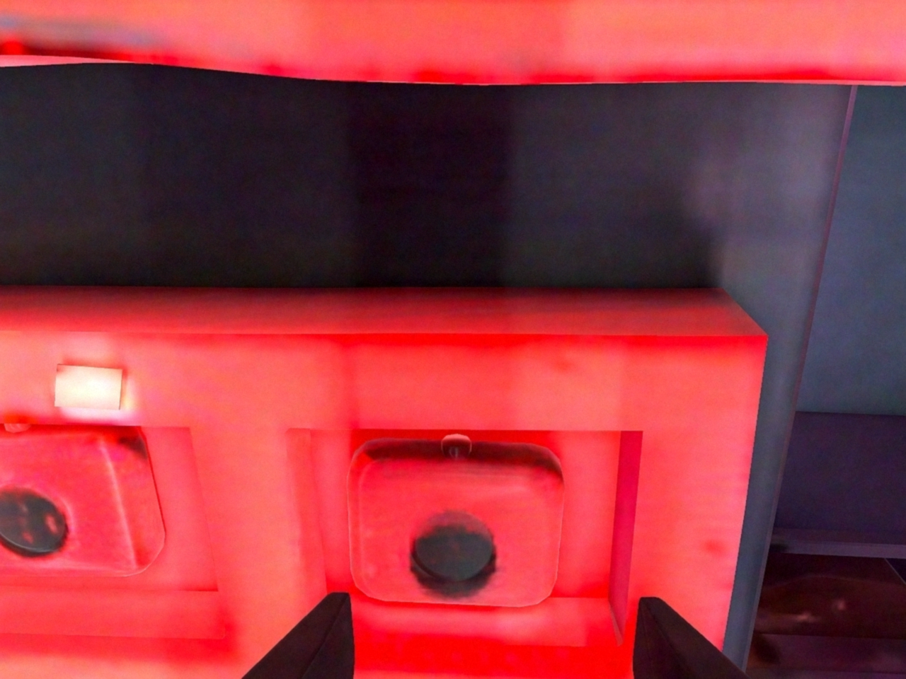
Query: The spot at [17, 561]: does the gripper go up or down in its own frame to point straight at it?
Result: down
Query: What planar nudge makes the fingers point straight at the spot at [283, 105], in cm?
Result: 3.8 cm left / 7.3 cm up
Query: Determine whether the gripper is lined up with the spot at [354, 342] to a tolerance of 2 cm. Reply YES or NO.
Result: NO
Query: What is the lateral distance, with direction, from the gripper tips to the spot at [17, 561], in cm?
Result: 9.3 cm left
